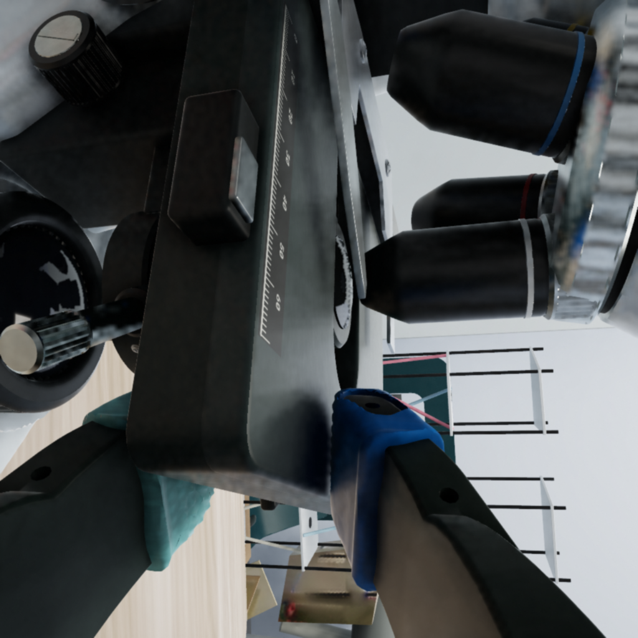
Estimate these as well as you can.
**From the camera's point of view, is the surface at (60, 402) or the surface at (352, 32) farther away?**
surface at (60, 402)

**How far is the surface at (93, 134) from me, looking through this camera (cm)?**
15

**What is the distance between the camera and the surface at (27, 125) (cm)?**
16

